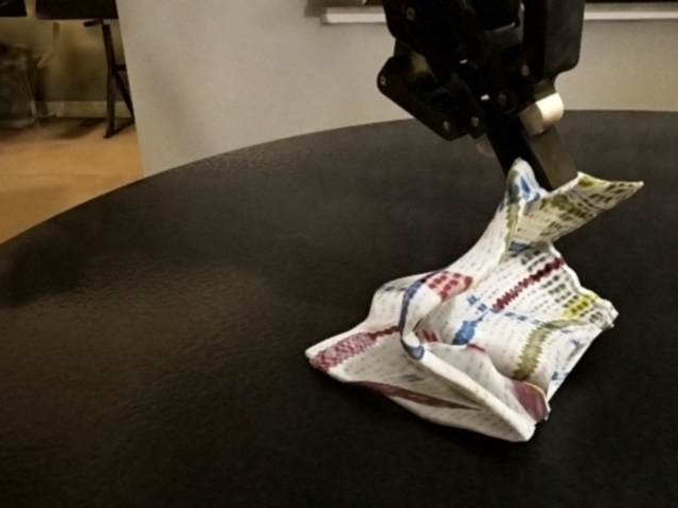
which one is more distant point [286, 360] or point [15, 305]
1. point [15, 305] 2. point [286, 360]
Answer: 1. point [15, 305]
Compute the depth of the white checkered cloth @ [463, 342] in camera coordinates.
1. 11.3 inches 2. 5.3 inches 3. 51.8 inches 4. 24.2 inches
Answer: 1. 11.3 inches
Distance from the white checkered cloth @ [463, 342] to point [15, 305]?
1. 21.9 inches 2. 2.3 inches 3. 4.9 inches 4. 10.3 inches
Answer: 4. 10.3 inches
